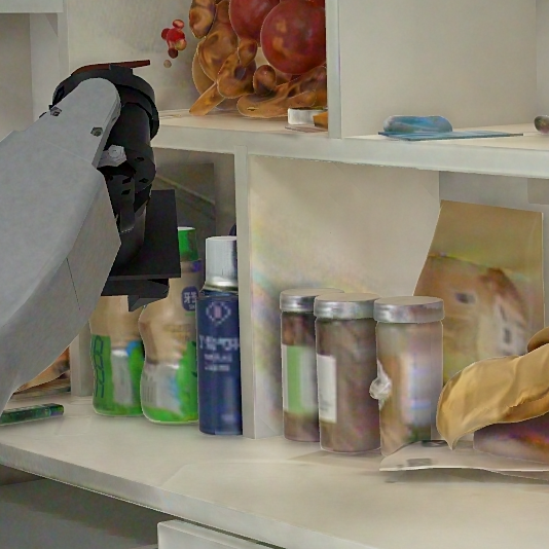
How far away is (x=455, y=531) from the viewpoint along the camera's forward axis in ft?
5.692

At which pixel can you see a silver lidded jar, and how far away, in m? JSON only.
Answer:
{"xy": [414, 415], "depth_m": 1.985}

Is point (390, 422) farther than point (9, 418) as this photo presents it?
No

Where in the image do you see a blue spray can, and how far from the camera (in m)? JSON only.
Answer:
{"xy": [224, 321], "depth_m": 2.097}

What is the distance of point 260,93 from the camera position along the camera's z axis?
219.9cm

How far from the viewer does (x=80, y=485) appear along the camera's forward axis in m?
2.004

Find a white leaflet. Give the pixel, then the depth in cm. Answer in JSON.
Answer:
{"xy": [418, 456], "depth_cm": 192.2}

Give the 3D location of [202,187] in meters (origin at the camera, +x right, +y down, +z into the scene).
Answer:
(-0.068, -0.081, 2.369)

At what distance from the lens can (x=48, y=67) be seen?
2711 millimetres

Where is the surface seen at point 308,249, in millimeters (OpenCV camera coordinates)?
(29, -21, 2110)

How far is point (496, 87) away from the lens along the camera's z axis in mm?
2043

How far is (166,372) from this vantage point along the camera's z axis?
216.2 centimetres

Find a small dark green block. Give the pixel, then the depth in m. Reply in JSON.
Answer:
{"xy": [8, 413], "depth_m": 2.184}

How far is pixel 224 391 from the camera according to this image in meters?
2.104

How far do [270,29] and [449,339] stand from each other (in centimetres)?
31.9

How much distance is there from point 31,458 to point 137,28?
461mm

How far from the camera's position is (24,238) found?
1.495 metres

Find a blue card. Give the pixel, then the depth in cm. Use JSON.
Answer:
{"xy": [474, 134], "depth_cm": 191.7}

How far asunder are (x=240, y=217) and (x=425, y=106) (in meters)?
0.188

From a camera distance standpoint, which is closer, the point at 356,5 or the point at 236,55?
the point at 356,5

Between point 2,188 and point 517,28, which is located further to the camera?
point 517,28

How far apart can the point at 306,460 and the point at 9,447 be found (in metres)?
0.261
